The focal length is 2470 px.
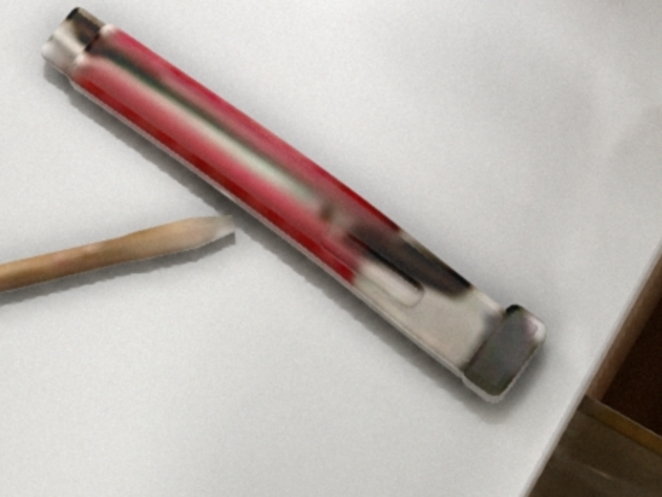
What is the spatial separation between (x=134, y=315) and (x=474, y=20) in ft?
0.37

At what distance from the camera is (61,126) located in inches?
24.15

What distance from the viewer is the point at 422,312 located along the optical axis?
0.59 m

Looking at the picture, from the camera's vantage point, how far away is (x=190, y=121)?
601mm

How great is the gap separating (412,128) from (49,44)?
92 millimetres

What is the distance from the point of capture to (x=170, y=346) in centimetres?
59.8

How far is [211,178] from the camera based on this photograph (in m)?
0.60

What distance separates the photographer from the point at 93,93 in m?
0.60

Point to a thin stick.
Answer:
(67, 262)

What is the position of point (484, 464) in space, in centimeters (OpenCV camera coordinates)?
(3.7, 5.2, 58.9)

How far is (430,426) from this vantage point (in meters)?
0.59

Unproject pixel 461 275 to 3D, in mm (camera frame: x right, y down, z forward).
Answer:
(32, 7, 601)

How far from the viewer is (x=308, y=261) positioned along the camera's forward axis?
603 mm

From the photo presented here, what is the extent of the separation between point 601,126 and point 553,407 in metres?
0.07

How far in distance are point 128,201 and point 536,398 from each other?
11.1 cm

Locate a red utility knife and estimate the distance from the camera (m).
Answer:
(168,118), 0.601 m
